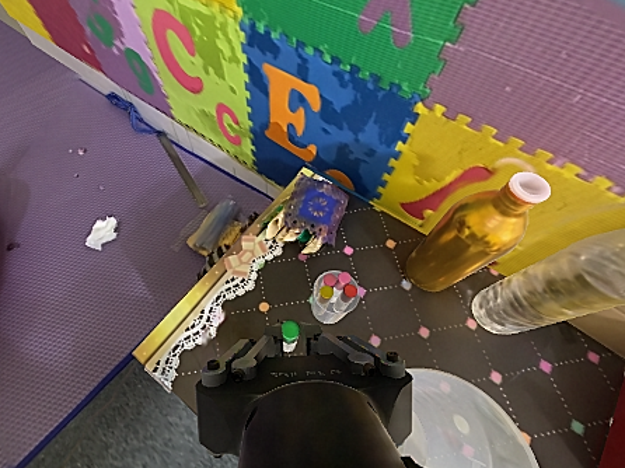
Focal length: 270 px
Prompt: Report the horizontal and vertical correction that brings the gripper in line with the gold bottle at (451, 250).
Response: right: 18.9 cm / up: 6.3 cm

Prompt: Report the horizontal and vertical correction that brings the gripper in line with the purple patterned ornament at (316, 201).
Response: right: 5.4 cm / up: 13.8 cm

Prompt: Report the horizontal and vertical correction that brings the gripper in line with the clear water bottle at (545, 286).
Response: right: 26.5 cm / up: 2.6 cm

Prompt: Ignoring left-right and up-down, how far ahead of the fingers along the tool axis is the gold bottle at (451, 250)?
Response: 7.8 cm

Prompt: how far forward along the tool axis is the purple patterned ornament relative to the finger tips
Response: 21.3 cm

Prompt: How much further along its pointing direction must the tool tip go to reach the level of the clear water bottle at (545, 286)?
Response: 4.2 cm

